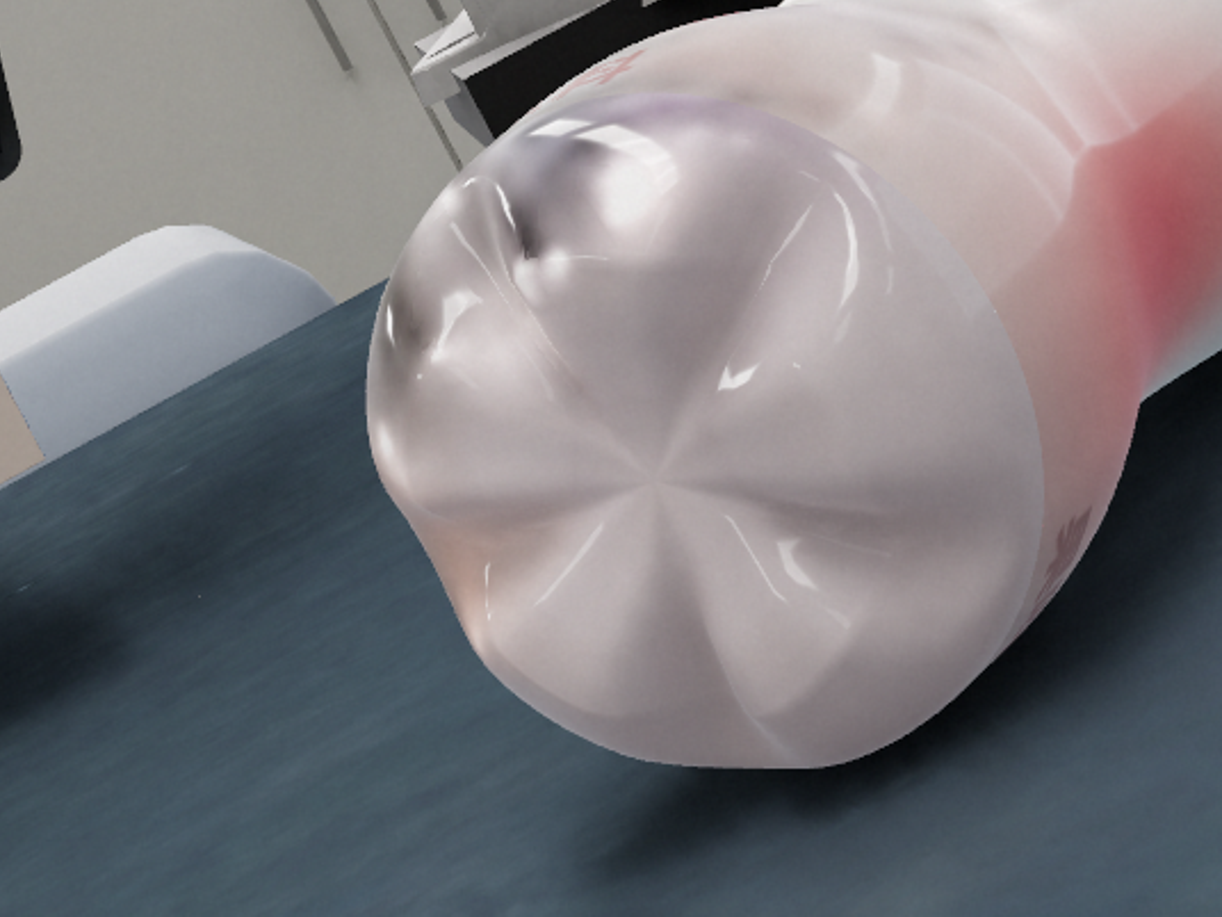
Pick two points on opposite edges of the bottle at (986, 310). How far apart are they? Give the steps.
Actual span: about 5.4 cm
Edges: (769, 9), (1114, 488)
Span in the image = sqrt((1114 - 769)^2 + (488 - 9)^2) = 590 px
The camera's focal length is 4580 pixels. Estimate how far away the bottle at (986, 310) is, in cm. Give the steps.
Depth = focal length * actual span / span in the image = 4580 * 5.4 / 590 = 41.9 cm
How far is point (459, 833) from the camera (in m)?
0.474
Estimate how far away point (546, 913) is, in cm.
42.8
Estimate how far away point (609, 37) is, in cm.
108.4
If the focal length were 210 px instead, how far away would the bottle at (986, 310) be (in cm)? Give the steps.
Depth = focal length * actual span / span in the image = 210 * 5.4 / 590 = 1.9 cm
